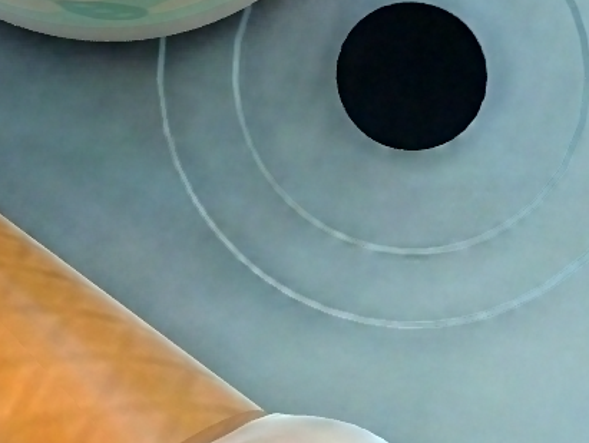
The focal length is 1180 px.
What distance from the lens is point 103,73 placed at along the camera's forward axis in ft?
0.446

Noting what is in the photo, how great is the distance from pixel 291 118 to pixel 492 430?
4.3 centimetres

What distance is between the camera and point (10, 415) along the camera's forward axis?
80 millimetres

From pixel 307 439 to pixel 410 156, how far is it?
0.066 meters

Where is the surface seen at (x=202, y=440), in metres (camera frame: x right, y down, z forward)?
(-0.006, 0.015, 0.083)

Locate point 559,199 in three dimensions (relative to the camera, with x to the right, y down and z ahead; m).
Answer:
(0.031, -0.003, 0.140)

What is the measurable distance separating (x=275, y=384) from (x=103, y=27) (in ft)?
0.146

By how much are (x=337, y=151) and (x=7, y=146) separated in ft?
0.125

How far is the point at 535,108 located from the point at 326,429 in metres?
0.071

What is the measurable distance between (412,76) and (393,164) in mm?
27

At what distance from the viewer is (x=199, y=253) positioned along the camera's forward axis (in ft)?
0.445

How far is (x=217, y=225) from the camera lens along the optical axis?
137 mm

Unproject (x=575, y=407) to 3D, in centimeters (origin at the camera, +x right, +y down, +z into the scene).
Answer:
(3.2, 2.1, 13.8)

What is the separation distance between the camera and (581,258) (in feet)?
0.458

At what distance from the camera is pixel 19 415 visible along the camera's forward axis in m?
0.080

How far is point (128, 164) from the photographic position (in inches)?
5.33

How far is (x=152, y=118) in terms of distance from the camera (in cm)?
13.6

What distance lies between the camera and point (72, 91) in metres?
0.135
